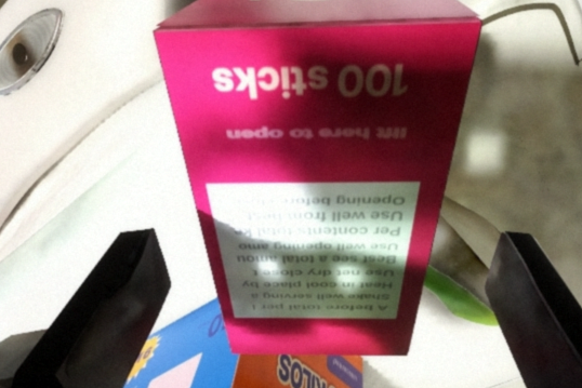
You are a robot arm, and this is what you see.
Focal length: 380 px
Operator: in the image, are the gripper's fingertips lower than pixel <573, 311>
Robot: no
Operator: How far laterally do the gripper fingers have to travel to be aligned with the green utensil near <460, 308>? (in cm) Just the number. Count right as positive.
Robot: +10.6
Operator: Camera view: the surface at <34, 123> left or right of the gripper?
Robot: left
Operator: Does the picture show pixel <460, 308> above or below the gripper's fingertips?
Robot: below
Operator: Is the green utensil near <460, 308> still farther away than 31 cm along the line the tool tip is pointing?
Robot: no
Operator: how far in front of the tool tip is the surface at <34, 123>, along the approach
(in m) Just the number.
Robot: 0.172
